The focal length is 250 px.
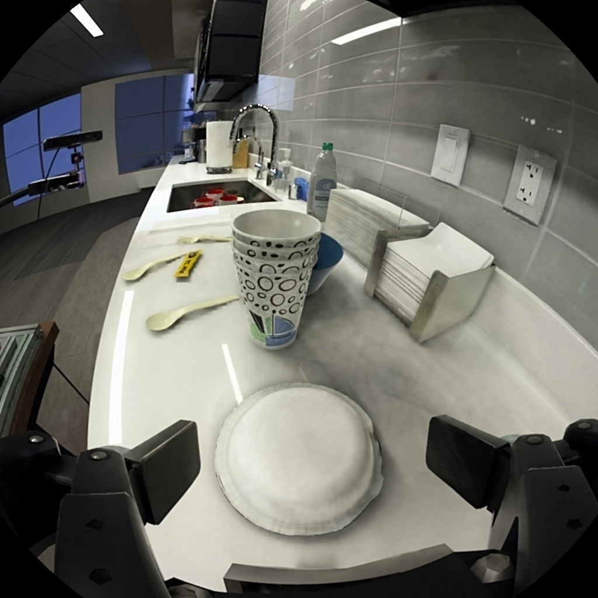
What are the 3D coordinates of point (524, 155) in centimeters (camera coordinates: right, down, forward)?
(34.3, -21.9, 23.3)

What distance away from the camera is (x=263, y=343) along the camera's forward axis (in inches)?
11.73

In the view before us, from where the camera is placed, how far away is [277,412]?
7.47 inches

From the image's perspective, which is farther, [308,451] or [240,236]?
[240,236]

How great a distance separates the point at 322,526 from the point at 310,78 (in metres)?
1.141

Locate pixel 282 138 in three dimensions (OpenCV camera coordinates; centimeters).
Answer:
(-7.8, -75.2, 102.2)

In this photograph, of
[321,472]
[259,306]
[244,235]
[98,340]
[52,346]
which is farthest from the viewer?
[98,340]

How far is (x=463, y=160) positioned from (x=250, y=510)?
56.5 cm

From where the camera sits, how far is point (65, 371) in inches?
41.08

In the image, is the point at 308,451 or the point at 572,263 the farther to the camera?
the point at 572,263

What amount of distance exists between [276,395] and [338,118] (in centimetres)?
77.7

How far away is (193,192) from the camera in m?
1.191

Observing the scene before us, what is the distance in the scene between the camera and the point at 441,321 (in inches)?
12.79

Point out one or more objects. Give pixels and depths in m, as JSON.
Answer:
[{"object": "paper towel roll", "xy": [222, 149], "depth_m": 1.238}, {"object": "plastic spoon", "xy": [162, 323], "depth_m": 0.318}, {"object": "metal napkin holder", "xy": [443, 302], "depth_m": 0.292}]

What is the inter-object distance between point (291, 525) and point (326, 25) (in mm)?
1185

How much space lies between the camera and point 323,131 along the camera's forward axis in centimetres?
72.1

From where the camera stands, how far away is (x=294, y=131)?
2.960 ft

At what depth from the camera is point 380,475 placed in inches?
6.82
